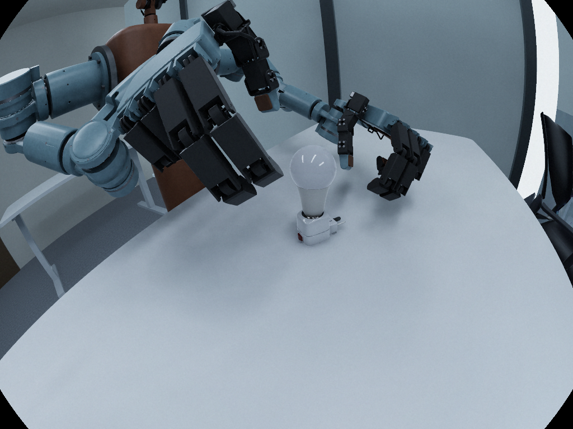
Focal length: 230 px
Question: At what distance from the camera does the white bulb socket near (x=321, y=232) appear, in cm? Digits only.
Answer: 32.8

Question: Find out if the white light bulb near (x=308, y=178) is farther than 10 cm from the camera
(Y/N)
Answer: Y.

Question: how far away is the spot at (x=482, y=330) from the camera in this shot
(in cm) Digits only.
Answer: 16.9

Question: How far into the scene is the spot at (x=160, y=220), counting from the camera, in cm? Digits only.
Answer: 44.2

